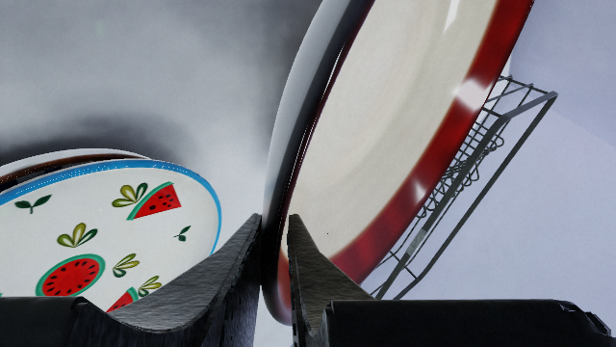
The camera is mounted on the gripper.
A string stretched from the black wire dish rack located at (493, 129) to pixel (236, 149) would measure 271 millimeters.
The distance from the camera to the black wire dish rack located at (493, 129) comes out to 479 millimeters.
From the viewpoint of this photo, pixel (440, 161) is 273 millimeters away.
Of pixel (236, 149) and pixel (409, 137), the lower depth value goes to pixel (409, 137).
